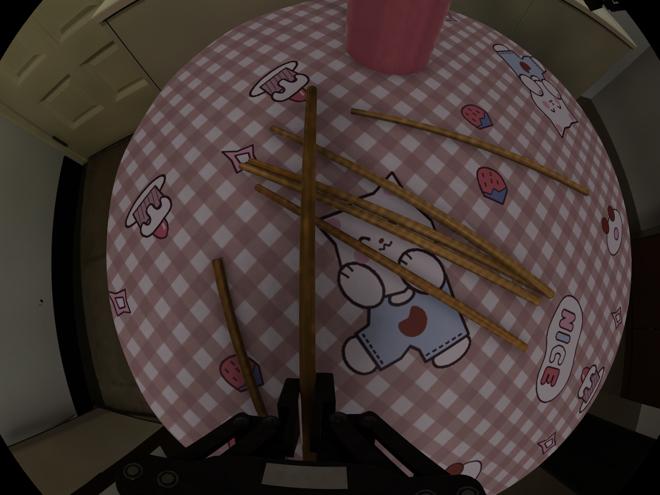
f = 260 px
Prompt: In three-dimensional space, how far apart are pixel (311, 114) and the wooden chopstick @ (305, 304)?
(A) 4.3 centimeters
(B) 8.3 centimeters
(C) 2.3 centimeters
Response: B

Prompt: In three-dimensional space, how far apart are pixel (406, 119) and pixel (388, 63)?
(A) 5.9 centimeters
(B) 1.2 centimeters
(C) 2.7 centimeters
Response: A

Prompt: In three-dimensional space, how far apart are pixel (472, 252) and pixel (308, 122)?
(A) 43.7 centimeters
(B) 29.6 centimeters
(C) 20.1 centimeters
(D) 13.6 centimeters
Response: D

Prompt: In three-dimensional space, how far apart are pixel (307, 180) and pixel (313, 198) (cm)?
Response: 0.8 centimeters

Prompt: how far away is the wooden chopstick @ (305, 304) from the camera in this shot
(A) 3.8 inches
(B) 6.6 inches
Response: A

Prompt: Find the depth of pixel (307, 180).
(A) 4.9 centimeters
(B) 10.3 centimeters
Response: B

